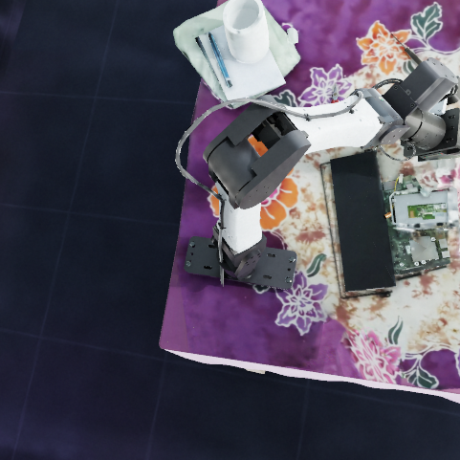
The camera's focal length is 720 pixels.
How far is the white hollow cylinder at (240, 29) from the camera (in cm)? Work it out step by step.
True size ≈ 8.0 cm
Endpoints: (225, 32), (266, 24)
Apparent size = √((266 − 225)² + (32 − 24)²) = 42 px
Distance from the camera = focal length × true size ÷ apparent size = 720 × 8.0 ÷ 42 = 137.1 cm
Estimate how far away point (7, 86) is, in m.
2.520
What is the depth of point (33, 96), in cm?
247.4
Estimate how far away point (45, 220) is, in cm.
232.3
